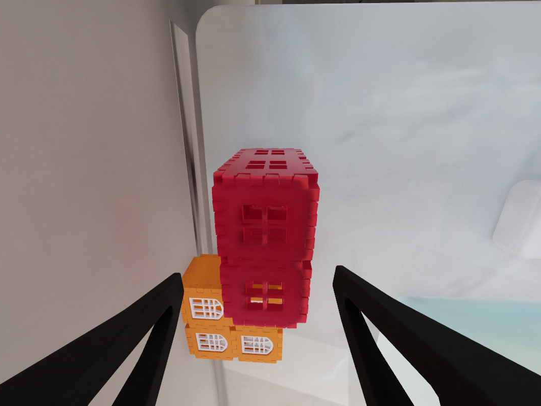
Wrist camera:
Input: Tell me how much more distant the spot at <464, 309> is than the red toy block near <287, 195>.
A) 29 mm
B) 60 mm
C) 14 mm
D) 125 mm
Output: D
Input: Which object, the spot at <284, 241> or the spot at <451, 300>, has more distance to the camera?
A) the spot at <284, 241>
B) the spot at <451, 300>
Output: B
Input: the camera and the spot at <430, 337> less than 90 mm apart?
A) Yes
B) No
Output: A
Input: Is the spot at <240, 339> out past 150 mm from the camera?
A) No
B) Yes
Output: B
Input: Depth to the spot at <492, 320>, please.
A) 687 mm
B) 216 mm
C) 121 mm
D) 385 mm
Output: B
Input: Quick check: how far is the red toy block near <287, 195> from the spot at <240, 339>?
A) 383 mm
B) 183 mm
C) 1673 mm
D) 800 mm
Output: B
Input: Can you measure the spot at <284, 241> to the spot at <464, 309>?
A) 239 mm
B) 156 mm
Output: A
